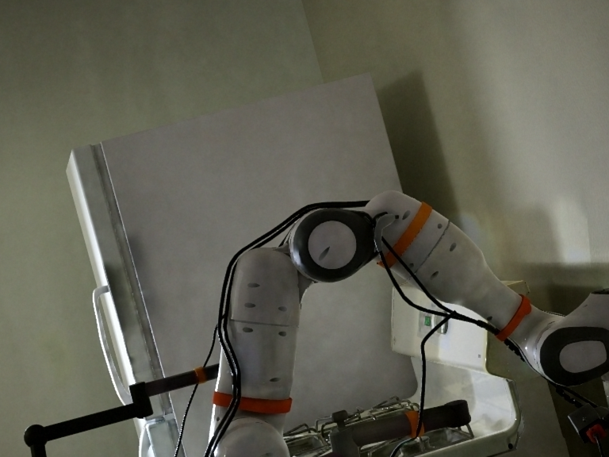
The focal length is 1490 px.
distance from camera to the grate seen at column 354, row 416?
Answer:
I'd say 333 cm.
Which is farther away in this picture, the flat panel seen at column 112, row 290 or pixel column 450, row 316?
Answer:
My answer is the flat panel seen at column 112, row 290.
Which of the two, pixel column 485, row 275 or pixel column 99, row 315, is further from the camera?
Answer:
Looks like pixel column 99, row 315.
Would pixel column 553, row 229 be farther from the viewpoint than pixel column 306, row 132?
Answer:
no
